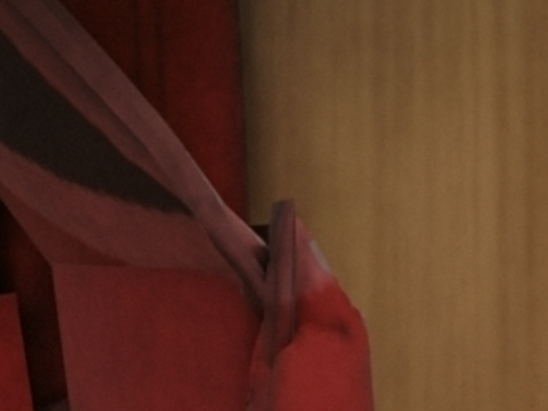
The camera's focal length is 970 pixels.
How much extra depth does point 395,48 have over point 146,367 (inches)? Number only.
Answer:
2
Q: distance between point 102,376 and point 395,48 (inches)? Number only.
Answer:
3
Which is nearer to the camera, would you say: point 66,241 or point 459,363?
Answer:
point 66,241
If you measured straight from point 66,241 to point 146,367 with a ruler, what would you get (inches)? Number only.
Answer:
1
What's the depth to point 391,13 (inches)? Number only.
Answer:
7
Quick one: depth of point 215,5 (inches)? Number only.
Answer:
7
What's the depth of point 102,376 in this frame (inches)? Number only.
Answer:
6
